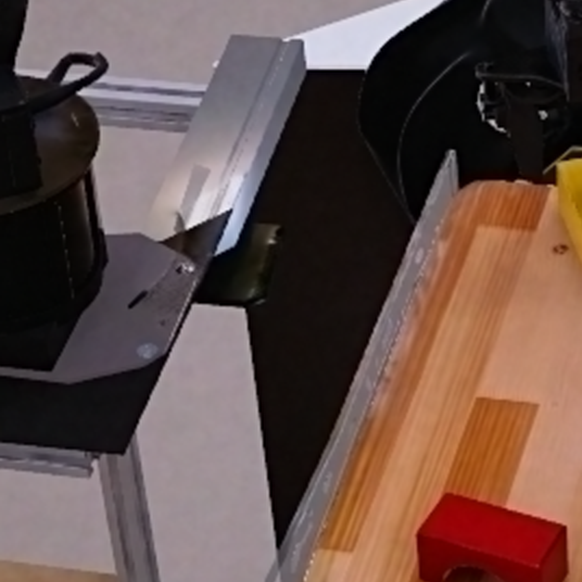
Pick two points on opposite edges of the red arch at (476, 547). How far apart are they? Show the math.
Actual span ≈ 7.1 cm
Endpoints: (417, 530), (568, 574)
Apparent span = √((568 - 417)² + (574 - 530)²) = 157 px
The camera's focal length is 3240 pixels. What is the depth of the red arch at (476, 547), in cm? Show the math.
Distance from the camera = focal length × actual span / apparent span = 3240 × 7.1 / 157 = 146.5 cm
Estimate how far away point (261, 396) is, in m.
2.00
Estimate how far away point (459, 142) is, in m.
1.82
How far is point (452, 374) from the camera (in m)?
1.56
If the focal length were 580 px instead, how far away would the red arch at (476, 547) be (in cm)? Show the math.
Distance from the camera = focal length × actual span / apparent span = 580 × 7.1 / 157 = 26.2 cm
